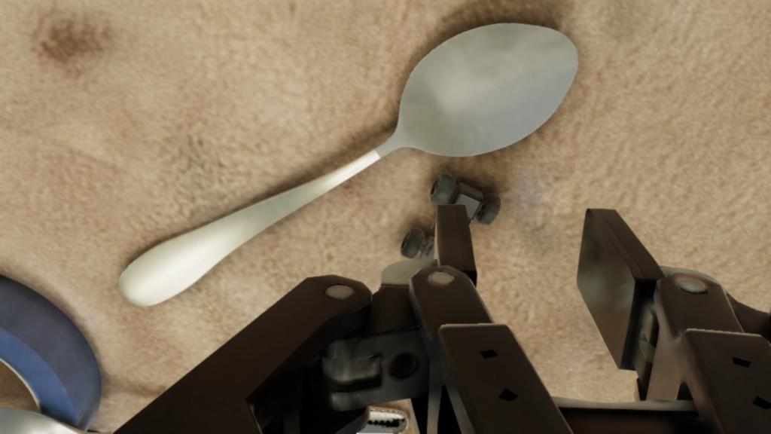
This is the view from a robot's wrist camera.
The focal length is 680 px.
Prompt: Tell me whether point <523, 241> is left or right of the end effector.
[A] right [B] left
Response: [A] right

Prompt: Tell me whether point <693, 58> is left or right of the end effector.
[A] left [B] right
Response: [B] right

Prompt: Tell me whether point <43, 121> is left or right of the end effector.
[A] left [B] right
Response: [A] left

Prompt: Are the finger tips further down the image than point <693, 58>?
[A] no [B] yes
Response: [B] yes

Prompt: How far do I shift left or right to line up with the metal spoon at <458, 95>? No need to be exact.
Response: Left by 1 centimeter

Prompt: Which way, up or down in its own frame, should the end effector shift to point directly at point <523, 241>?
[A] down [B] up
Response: [A] down

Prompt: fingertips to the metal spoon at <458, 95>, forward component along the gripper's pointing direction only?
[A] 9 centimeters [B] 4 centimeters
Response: [A] 9 centimeters

